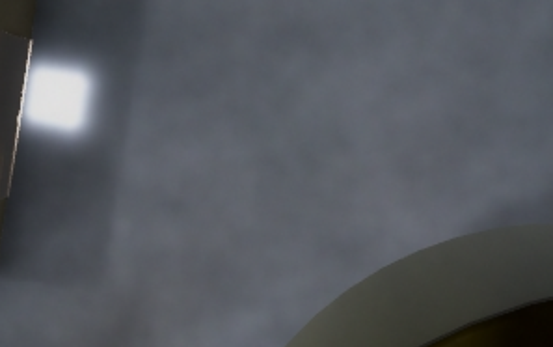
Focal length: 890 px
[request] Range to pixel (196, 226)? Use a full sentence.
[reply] From the viewpoint of this photo, pixel (196, 226) is 10.9 inches away.
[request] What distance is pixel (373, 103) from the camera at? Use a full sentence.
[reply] The camera sees pixel (373, 103) at a depth of 10.8 inches.
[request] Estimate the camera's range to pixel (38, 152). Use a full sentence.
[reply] Pixel (38, 152) is at a depth of 10.9 inches.
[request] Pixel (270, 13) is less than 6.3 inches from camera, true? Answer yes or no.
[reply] No.
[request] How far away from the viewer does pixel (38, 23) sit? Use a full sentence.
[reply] The distance from the camera to pixel (38, 23) is 10.8 inches.
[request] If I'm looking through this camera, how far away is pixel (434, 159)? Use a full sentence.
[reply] Pixel (434, 159) sits 10.8 inches from the camera.
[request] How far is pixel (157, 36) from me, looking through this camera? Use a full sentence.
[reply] Along the camera's viewing axis, pixel (157, 36) is 10.8 inches out.
